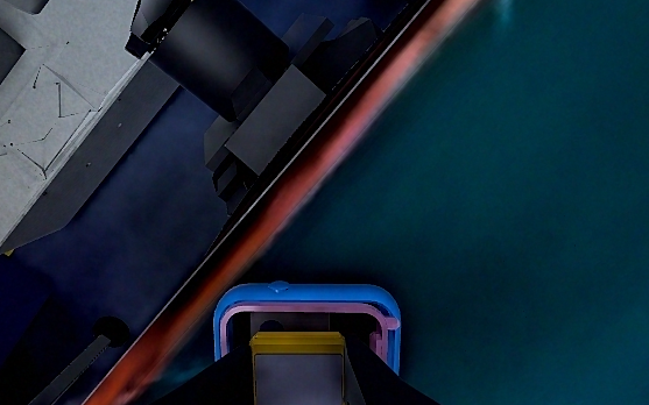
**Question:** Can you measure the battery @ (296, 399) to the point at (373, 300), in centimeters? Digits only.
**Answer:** 2.9

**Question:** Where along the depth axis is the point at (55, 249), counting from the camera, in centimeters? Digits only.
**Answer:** 88.3

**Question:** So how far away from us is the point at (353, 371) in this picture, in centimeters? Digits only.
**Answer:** 7.5

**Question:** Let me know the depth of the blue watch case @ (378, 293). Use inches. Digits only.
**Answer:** 4.2

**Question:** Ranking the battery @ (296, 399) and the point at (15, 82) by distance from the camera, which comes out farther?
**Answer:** point at (15, 82)

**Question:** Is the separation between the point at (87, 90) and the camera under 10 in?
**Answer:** no

